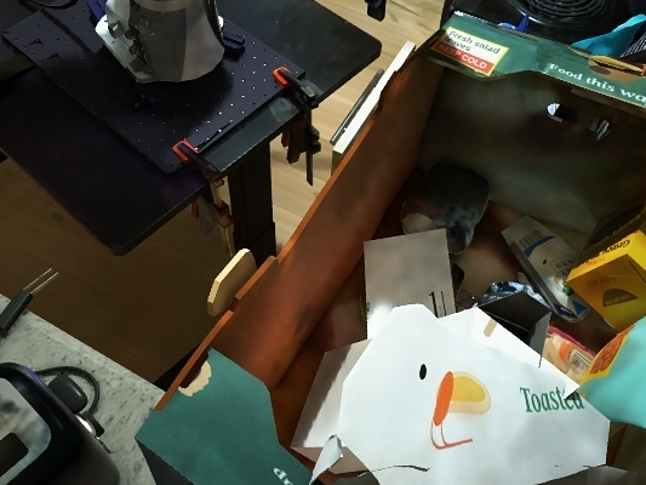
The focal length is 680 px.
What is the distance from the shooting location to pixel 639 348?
0.71 m

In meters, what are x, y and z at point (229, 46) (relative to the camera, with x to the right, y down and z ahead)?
(-0.156, -0.328, 1.141)

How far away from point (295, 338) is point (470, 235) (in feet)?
0.95

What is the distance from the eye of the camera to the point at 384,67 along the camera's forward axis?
94.77 inches

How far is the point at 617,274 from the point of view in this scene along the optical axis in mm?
808

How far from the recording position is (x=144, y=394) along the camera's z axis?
0.85m

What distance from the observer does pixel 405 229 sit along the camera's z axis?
0.96 metres

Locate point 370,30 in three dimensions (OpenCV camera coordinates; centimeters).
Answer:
(17.2, -77.2, 250.5)

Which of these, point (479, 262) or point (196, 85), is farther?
point (196, 85)

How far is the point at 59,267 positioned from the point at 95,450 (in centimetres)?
136.5

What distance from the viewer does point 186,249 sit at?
77.93 inches

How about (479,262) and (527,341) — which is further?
(479,262)

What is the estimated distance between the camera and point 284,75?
111.7 centimetres

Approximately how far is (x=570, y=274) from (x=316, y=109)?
5.044 feet

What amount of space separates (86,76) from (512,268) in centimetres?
74.8

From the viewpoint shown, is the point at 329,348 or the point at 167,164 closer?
the point at 329,348

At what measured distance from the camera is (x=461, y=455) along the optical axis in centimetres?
50.8
